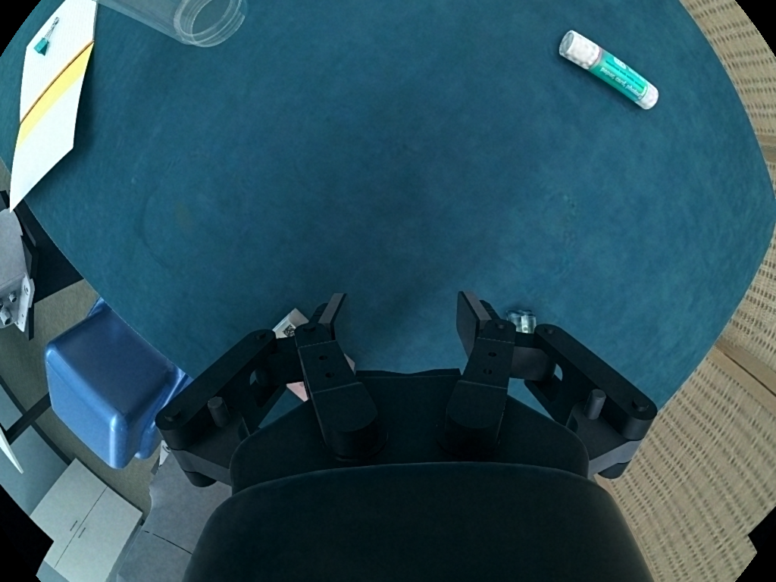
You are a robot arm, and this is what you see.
* **the spot at pixel (603, 69) left/right of gripper:** Right.
* **the spot at pixel (603, 69) along-axis offset from fingertips:** 2.8 in.
* **Hand cam up/down from the gripper's centerline for the spot at pixel (603, 69):** Up.
